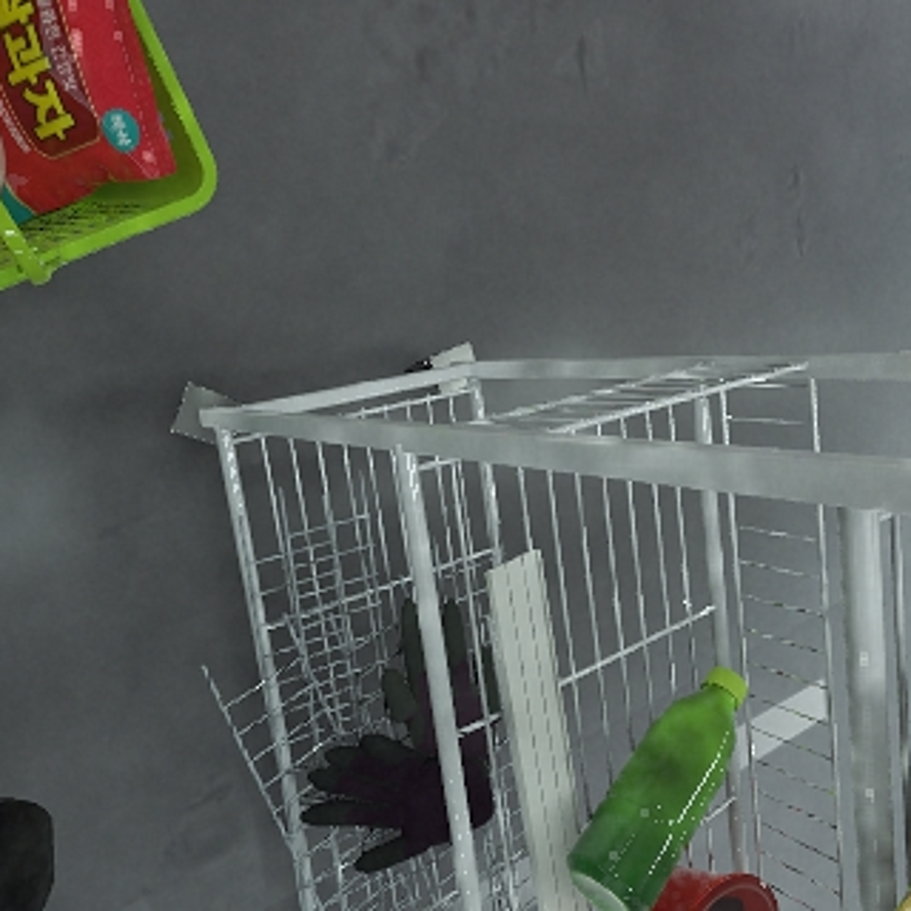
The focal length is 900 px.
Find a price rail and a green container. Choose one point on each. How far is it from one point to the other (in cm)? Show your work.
Price rail: at (516, 604), depth ≈ 54.4 cm
Green container: at (704, 738), depth ≈ 59.7 cm
Offset in the image plane ≈ 16.0 cm
Depth offset = 59.7 - 54.4 = 5.3 cm
Straight-line distance = √(offset in the image plane² + depth offset²) = √(16.0² + 5.3²) = 16.9 cm
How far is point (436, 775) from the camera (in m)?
0.805
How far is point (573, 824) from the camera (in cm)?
59.0
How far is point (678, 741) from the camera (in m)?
0.595
